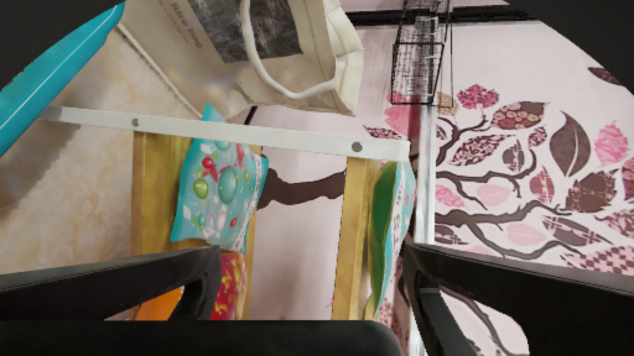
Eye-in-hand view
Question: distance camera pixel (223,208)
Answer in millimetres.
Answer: 285 millimetres.

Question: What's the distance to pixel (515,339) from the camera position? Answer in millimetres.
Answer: Approximately 407 millimetres.

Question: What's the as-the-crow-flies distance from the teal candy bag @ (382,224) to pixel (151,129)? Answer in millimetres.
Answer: My estimate is 187 millimetres.

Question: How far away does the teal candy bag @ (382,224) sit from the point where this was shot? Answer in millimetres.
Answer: The depth is 212 millimetres.

